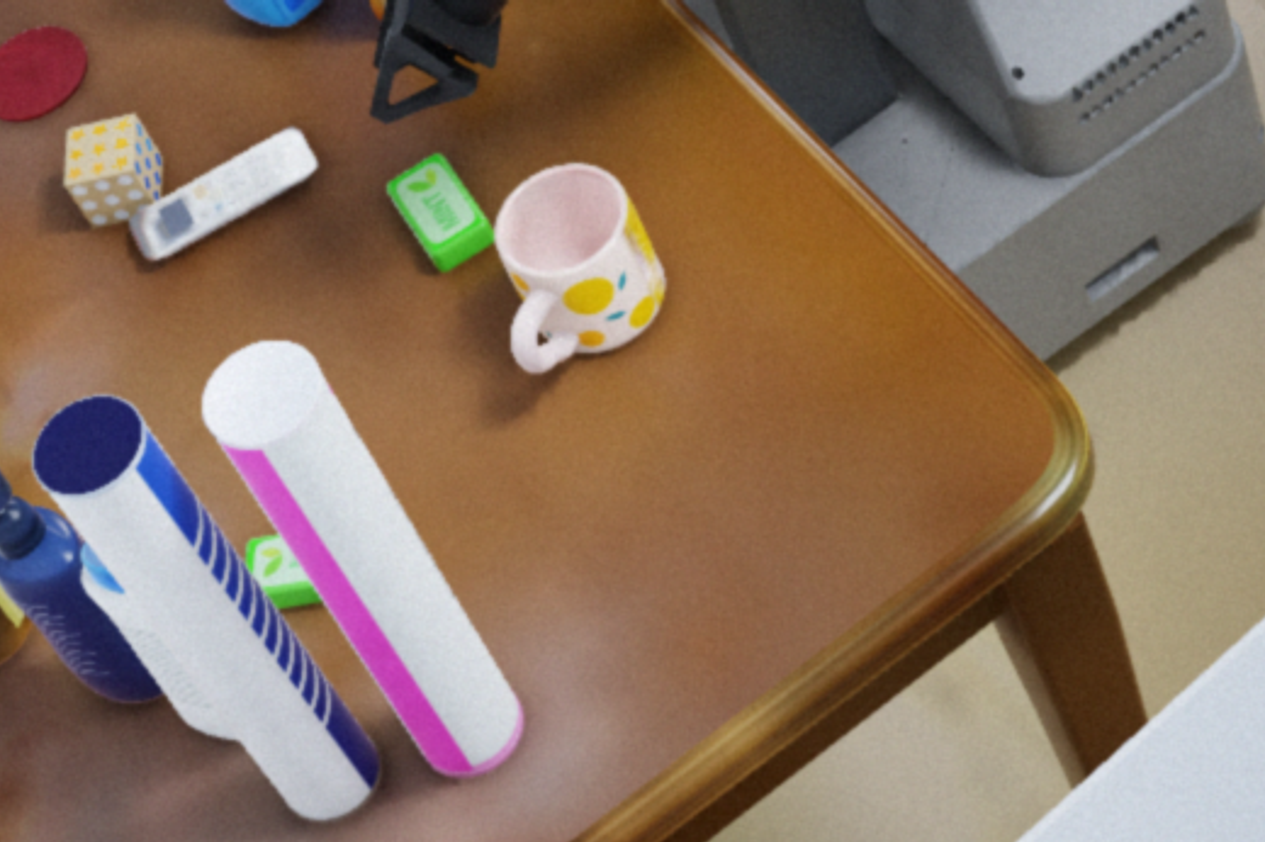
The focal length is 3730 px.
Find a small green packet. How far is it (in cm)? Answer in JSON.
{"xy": [458, 237], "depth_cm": 260.7}
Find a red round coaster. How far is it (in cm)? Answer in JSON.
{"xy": [15, 88], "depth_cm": 285.3}
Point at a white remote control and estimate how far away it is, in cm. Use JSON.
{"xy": [186, 208], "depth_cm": 271.1}
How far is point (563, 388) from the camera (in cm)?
253.5
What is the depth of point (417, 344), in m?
2.596
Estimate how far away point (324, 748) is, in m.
2.342
